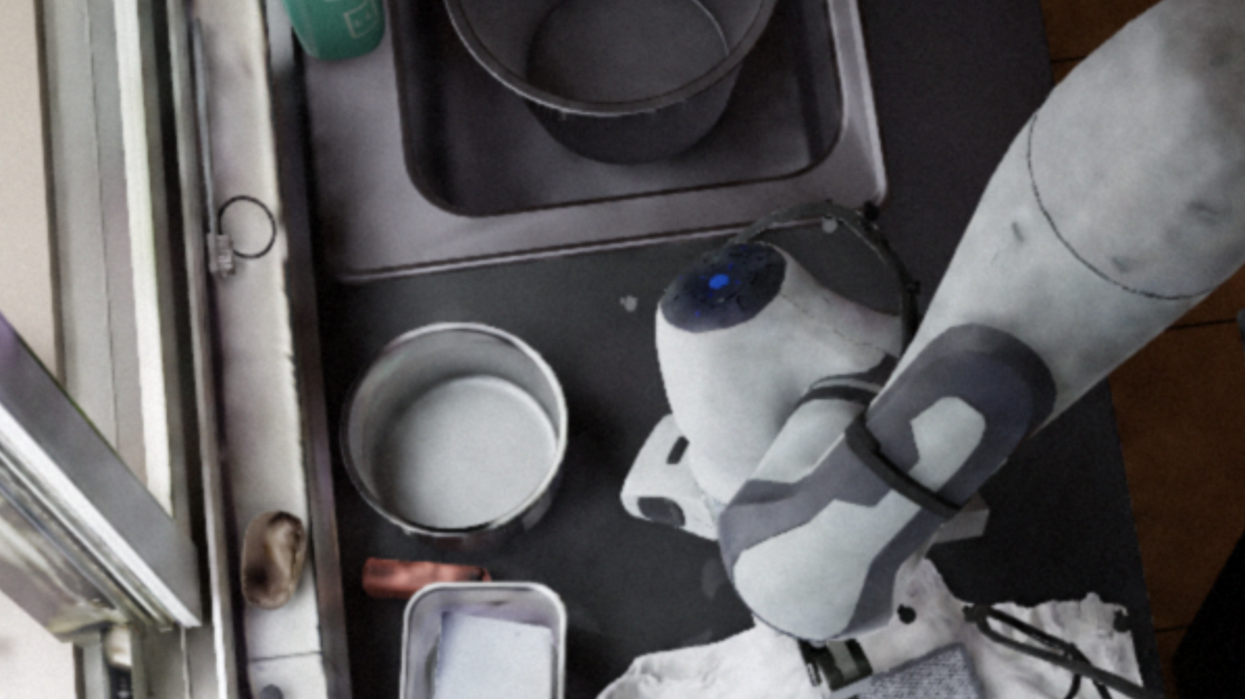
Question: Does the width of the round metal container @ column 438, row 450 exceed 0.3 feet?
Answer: Yes

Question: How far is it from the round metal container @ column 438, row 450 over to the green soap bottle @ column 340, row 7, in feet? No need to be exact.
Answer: Going straight from the round metal container @ column 438, row 450 to the green soap bottle @ column 340, row 7 covers 1 foot.

